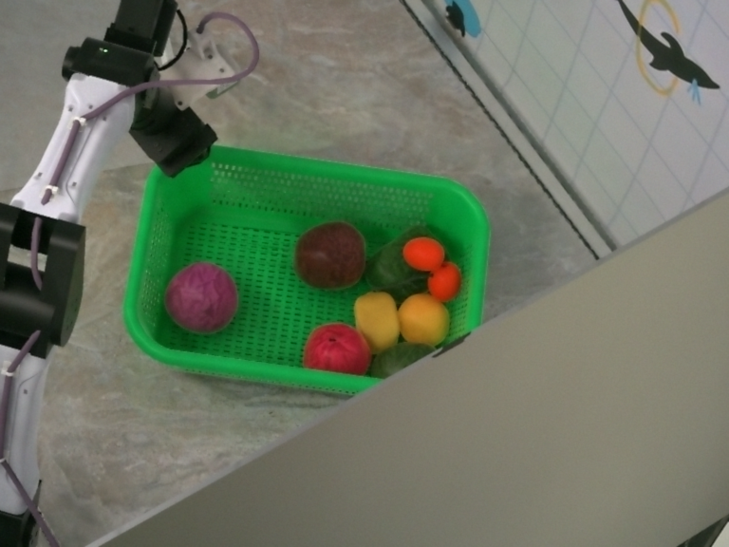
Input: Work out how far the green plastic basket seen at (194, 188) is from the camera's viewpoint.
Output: 243 centimeters
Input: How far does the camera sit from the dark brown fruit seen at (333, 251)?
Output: 237 centimeters
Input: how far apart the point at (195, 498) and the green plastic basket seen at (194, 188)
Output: 112 centimeters
